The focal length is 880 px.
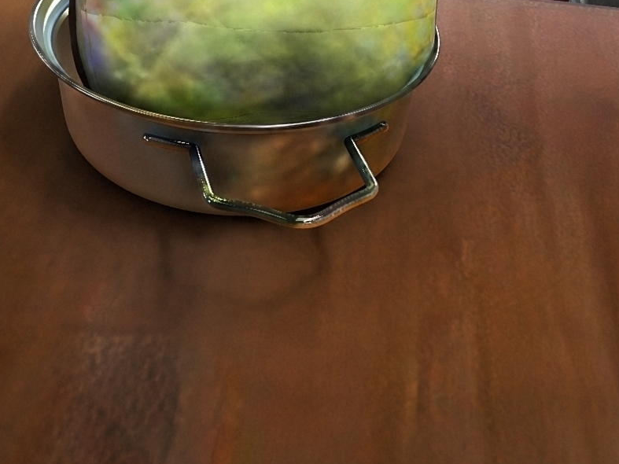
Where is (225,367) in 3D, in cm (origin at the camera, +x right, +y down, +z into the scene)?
(-1.6, 2.6, 17.0)

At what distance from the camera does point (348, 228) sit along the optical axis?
8.07 inches

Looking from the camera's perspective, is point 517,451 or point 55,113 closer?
point 517,451

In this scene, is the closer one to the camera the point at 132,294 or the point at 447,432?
the point at 447,432

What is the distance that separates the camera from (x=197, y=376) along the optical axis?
0.549 feet

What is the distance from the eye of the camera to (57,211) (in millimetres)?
202

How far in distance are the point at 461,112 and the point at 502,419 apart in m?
0.110

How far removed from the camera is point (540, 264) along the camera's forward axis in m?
0.200

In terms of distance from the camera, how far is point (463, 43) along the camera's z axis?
0.927 ft

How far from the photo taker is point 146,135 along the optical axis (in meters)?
0.189

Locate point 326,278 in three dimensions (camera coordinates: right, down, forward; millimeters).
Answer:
(4, 10, 191)

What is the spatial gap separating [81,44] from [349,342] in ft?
0.301

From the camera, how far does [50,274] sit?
186 millimetres

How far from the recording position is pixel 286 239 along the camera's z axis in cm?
20.0

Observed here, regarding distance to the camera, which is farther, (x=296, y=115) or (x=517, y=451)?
(x=296, y=115)

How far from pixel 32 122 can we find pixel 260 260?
0.078 metres

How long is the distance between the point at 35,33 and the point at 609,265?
14.3cm

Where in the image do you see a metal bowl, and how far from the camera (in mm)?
[175, 176], 195 mm
